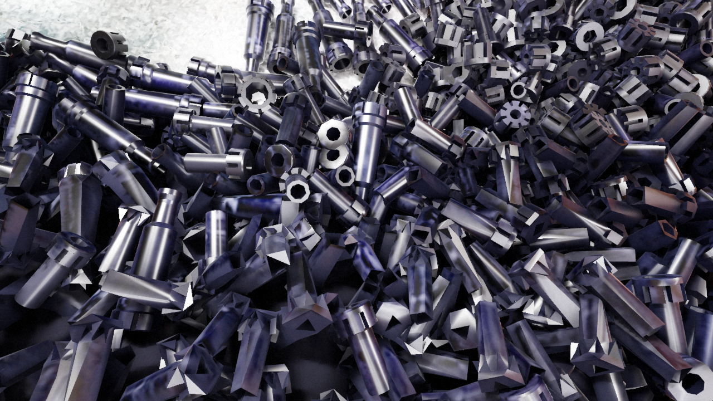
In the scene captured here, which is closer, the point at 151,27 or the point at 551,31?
the point at 551,31

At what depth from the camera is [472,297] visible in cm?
20.9

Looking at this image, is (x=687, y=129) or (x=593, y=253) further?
(x=687, y=129)

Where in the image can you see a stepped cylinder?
(254, 45)

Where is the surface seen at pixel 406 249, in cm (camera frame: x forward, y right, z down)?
(22.9, 2.9, 2.8)

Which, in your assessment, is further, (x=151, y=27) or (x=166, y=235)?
(x=151, y=27)

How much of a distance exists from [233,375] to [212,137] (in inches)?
6.02

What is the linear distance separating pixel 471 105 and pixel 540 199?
0.258ft

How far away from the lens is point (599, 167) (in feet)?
0.778

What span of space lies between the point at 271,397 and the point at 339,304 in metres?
0.049

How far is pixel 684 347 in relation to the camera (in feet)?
0.579

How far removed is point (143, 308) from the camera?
19.7 cm

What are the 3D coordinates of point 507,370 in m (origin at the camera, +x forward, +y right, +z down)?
(0.162, 0.062, 0.070)

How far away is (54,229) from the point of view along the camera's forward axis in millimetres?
244

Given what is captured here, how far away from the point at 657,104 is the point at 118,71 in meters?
0.387

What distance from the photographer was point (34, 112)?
276 mm

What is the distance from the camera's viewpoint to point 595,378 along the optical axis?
0.180 metres

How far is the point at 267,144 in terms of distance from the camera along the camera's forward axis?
0.238 m
